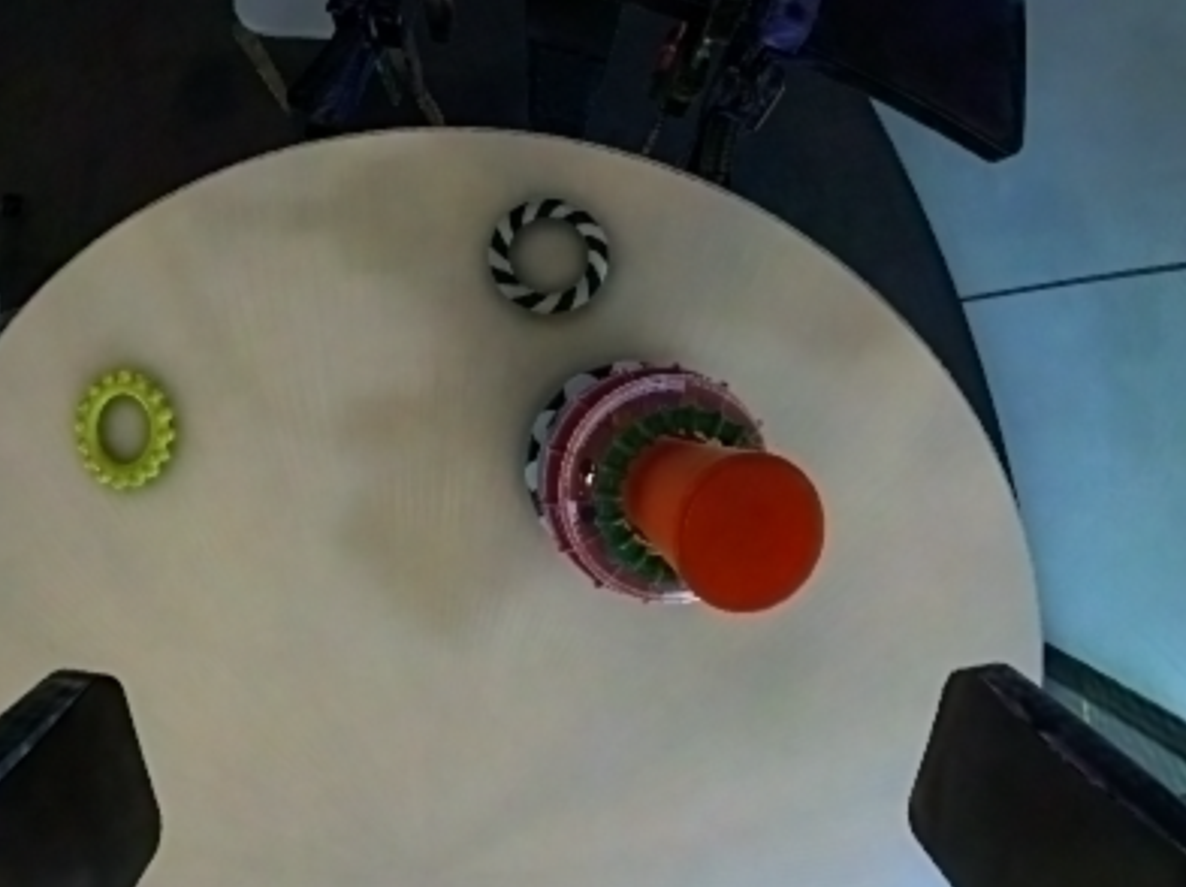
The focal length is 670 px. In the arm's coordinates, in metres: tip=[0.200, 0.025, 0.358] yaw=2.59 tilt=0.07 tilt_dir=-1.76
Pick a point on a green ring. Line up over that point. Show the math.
Green ring: at (650, 426)
Spot straight below the gripper: (526, 464)
Gap right in the image ≈ 0.039 m
Gap up in the image ≈ 0.024 m
Image right, in the arm's axes = (cos(yaw), sin(yaw)) = (cos(2.59), sin(2.59)) = (-0.852, 0.524)
Image up, in the arm's axes = (-sin(yaw), cos(yaw)) = (-0.524, -0.852)
Move = gap right × image right + gap up × image up = 0.039 × (-0.852, 0.524) + 0.024 × (-0.524, -0.852) = (-0.046, 0.000) m
Target = tip + move = (0.200, 0.025) + (-0.046, 0.000) = (0.154, 0.025) m
Length of the move = √((-0.046)² + 0.000²) = 0.046 m
Lined up before moving (within 0.02 m)? 0.046 ≥ 0.02, so no
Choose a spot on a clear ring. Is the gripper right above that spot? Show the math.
Clear ring: at (602, 426)
Spot straight below the gripper: (526, 464)
Gap right in the image ≈ 0.024 m
Gap up in the image ≈ 0.023 m
Image right, in the arm's axes = (cos(yaw), sin(yaw)) = (cos(2.59), sin(2.59)) = (-0.852, 0.524)
Image up, in the arm's axes = (-sin(yaw), cos(yaw)) = (-0.524, -0.852)
Move = gap right × image right + gap up × image up = 0.024 × (-0.852, 0.524) + 0.023 × (-0.524, -0.852) = (-0.033, -0.007) m
Target = tip + move = (0.200, 0.025) + (-0.033, -0.007) = (0.167, 0.018) m
Length of the move = √((-0.033)² + (-0.007)²) = 0.034 m
Lined up (within 0.02 m)? 0.034 ≥ 0.02, so no
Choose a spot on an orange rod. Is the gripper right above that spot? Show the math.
Orange rod: at (707, 523)
Spot straight below the gripper: (526, 464)
Gap right in the image ≈ 0.042 m
Gap up in the image ≈ 0.005 m, after correcting for the viewing angle (in raw pixels, the point is below the landing spot)
Image right, in the arm's axes = (cos(yaw), sin(yaw)) = (cos(2.59), sin(2.59)) = (-0.852, 0.524)
Image up, in the arm's axes = (-sin(yaw), cos(yaw)) = (-0.524, -0.852)
Move = gap right × image right + gap up × image up = 0.042 × (-0.852, 0.524) + 0.005 × (-0.524, -0.852) = (-0.038, 0.018) m
Target = tip + move = (0.200, 0.025) + (-0.038, 0.018) = (0.162, 0.043) m
Length of the move = √((-0.038)² + 0.018²) = 0.042 m
Lined up (within 0.02 m)? 0.042 ≥ 0.02, so no
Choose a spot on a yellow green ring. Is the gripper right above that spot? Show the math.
Yellow green ring: at (98, 390)
Spot straight below the gripper: (526, 464)
Gap right in the image ≈ -0.245 m
Gap up in the image ≈ 0.044 m
Image right, in the arm's axes = (cos(yaw), sin(yaw)) = (cos(2.59), sin(2.59)) = (-0.852, 0.524)
Image up, in the arm's axes = (-sin(yaw), cos(yaw)) = (-0.524, -0.852)
Move = gap right × image right + gap up × image up = -0.245 × (-0.852, 0.524) + 0.044 × (-0.524, -0.852) = (0.186, -0.166) m
Target = tip + move = (0.200, 0.025) + (0.186, -0.166) = (0.386, -0.141) m
Length of the move = √(0.186² + (-0.166)²) = 0.249 m
Lined up (within 0.02 m)? 0.249 ≥ 0.02, so no
